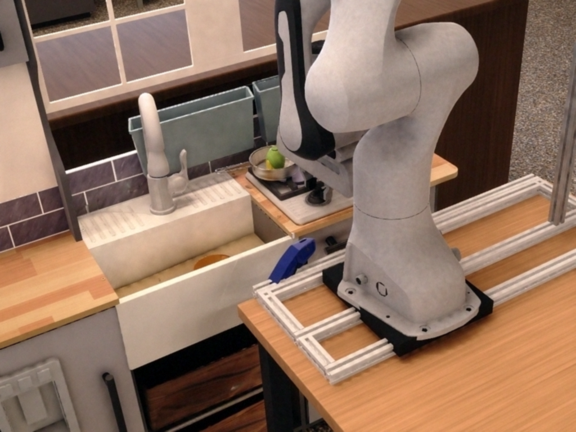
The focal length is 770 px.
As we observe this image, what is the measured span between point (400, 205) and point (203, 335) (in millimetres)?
484

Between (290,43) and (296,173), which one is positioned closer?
(290,43)

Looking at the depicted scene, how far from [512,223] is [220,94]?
591 millimetres

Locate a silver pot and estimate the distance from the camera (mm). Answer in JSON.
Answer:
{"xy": [278, 175], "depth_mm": 1440}

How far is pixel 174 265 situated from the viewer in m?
1.464

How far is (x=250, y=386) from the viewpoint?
151.6 cm

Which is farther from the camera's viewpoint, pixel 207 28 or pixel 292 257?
pixel 207 28

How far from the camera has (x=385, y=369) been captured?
1067 millimetres

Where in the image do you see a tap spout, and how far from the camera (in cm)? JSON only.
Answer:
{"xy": [152, 119], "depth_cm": 123.9}

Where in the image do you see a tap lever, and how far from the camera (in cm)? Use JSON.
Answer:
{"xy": [176, 178], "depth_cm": 142.8}

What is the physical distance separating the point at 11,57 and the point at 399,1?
0.604m

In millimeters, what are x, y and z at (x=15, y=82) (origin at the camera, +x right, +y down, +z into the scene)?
(-439, -215, 1236)

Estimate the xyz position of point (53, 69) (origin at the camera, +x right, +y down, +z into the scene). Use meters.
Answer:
(-0.513, -0.321, 1.680)

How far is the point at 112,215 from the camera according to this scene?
56.73 inches

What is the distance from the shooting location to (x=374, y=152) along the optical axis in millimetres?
1053

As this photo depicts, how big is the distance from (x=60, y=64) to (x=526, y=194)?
1.032 metres

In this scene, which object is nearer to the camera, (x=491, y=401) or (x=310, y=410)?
(x=491, y=401)

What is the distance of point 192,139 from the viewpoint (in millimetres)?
1447

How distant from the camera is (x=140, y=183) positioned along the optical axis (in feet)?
4.841

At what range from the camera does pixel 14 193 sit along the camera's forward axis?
132.2cm
